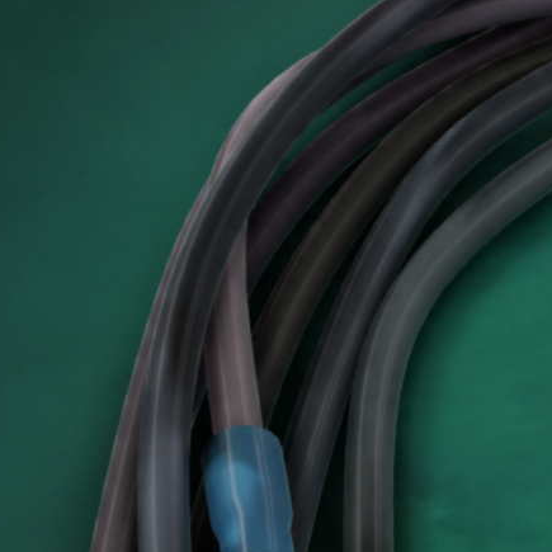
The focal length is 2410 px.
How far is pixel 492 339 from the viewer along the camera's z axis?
40.5 centimetres

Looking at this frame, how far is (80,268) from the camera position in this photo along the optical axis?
42.4 cm

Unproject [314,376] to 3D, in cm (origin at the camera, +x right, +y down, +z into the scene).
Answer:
(0.6, 1.6, 38.9)

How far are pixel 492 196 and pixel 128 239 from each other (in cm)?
6.5

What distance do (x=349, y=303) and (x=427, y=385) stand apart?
0.062 feet

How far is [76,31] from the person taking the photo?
18.72 inches

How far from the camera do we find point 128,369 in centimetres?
40.4

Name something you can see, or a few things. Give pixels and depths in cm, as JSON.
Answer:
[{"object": "dark grey cable", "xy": [551, 160], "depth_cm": 42.5}]

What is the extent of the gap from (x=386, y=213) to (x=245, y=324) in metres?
0.04

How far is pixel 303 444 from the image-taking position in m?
0.38

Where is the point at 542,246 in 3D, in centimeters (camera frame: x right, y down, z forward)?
(4.7, -0.5, 42.1)

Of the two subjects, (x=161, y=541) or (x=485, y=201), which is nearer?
(x=161, y=541)

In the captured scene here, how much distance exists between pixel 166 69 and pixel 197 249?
90mm

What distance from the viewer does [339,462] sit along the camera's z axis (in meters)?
0.39

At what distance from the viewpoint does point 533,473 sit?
38.2 cm

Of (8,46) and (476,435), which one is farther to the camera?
(8,46)

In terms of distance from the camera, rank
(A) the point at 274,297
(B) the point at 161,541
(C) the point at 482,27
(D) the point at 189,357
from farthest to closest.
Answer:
(C) the point at 482,27
(A) the point at 274,297
(D) the point at 189,357
(B) the point at 161,541

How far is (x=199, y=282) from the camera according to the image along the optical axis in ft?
1.24
